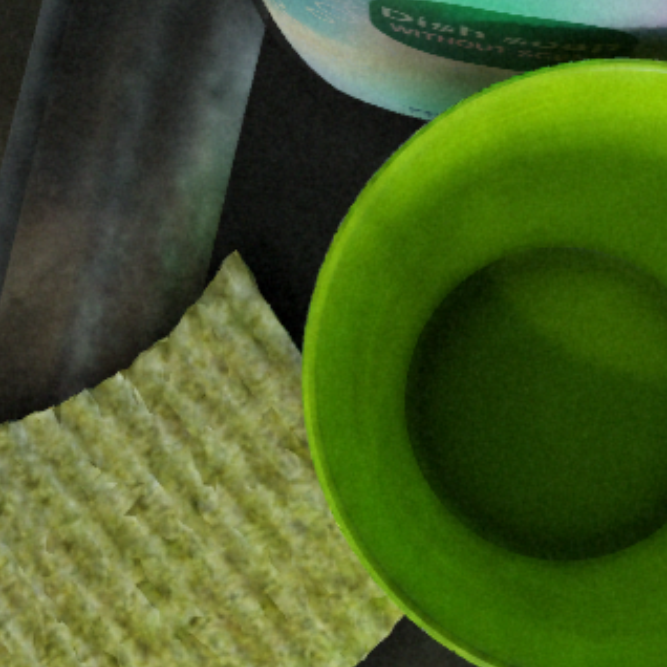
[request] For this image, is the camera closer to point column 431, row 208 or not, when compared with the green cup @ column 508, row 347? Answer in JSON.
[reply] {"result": true}
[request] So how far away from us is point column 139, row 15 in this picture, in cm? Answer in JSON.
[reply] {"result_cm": 38.9}
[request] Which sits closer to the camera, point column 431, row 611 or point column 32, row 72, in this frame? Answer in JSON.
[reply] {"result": "point column 431, row 611"}
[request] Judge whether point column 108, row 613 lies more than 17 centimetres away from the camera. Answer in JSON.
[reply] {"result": true}
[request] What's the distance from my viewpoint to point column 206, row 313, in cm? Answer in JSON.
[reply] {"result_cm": 36.9}
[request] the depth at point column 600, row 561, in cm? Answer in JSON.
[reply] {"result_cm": 37.3}
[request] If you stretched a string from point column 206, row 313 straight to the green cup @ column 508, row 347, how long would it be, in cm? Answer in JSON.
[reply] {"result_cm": 5.8}
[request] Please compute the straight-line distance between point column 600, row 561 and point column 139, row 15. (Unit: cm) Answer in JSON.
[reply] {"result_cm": 13.5}
